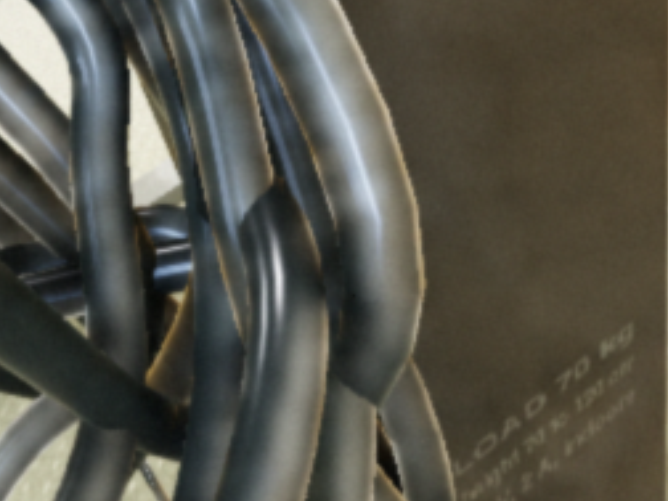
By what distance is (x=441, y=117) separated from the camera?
145 mm

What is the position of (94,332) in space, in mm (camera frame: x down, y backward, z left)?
(9, -91, 27)

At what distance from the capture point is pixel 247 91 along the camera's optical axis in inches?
3.34

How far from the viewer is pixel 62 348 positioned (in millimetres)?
72

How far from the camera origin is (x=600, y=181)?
0.592ft

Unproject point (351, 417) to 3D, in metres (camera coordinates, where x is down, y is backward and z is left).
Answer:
(0.016, -0.082, -0.001)

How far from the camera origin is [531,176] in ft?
0.545

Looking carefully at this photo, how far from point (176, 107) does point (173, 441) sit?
37 millimetres

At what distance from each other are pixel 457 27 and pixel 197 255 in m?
0.065

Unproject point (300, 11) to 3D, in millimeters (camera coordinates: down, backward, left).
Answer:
(-19, -72, 3)

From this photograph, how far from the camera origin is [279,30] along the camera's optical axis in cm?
7.2

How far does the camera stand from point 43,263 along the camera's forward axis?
0.114 m

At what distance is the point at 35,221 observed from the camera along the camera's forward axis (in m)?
0.110

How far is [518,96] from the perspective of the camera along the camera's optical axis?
155 mm
